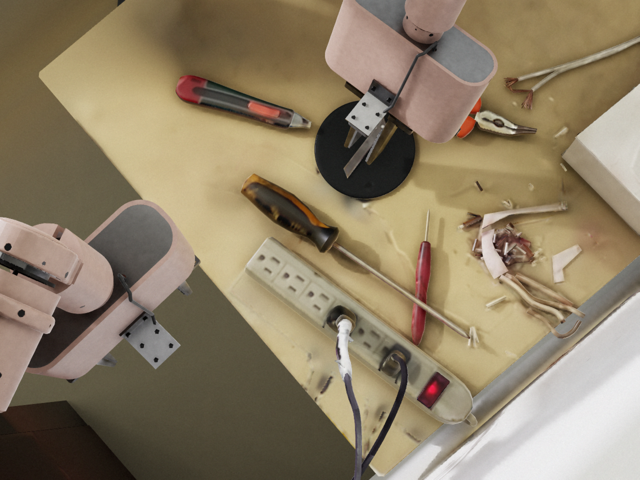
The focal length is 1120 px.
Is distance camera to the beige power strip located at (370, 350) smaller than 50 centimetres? no
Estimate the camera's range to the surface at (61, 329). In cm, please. 79.6 centimetres
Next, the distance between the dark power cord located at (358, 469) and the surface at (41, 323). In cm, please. 47.1 centimetres
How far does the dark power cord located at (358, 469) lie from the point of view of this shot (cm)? 103.7 centimetres
